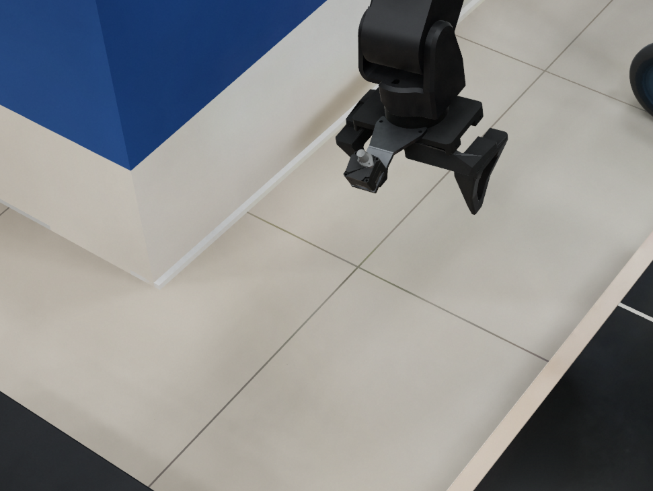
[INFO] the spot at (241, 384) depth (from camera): 2.47 m
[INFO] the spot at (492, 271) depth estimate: 2.61 m
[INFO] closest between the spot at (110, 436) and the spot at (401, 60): the spot at (401, 60)
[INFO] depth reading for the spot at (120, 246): 2.61 m
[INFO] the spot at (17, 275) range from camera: 2.67 m
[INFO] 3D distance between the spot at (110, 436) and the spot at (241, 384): 0.23 m
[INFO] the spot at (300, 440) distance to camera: 2.38 m
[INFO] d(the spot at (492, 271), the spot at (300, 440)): 0.47 m
